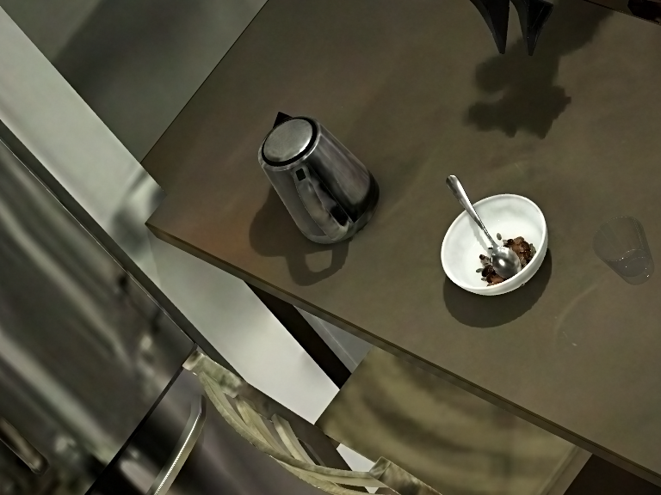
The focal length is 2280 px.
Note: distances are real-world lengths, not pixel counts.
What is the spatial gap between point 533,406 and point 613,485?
3.341 ft

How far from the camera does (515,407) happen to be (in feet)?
10.458

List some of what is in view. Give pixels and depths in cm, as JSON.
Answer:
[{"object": "clear glass", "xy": [628, 250], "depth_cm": 321.6}, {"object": "white bowl", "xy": [513, 216], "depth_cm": 333.0}, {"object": "silver spoon", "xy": [509, 265], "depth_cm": 329.1}]

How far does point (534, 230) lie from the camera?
3.306 meters

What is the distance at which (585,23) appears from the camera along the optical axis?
3.529 meters

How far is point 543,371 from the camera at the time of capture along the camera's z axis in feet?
10.483

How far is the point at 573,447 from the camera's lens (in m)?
3.468

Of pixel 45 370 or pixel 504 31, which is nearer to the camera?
pixel 504 31

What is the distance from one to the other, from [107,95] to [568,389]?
5.530 feet

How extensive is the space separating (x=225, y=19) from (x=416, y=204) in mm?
1360

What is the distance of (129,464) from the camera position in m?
3.802

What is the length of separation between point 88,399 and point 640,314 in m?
0.979

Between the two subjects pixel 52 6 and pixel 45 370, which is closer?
pixel 45 370

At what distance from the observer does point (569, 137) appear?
3415 millimetres

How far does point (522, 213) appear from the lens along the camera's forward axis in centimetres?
331.8

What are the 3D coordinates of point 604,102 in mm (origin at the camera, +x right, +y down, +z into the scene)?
(412, -218, 3422)

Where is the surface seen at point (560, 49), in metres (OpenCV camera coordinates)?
(0.356, -0.307, 3.522)

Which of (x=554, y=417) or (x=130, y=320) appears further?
(x=130, y=320)
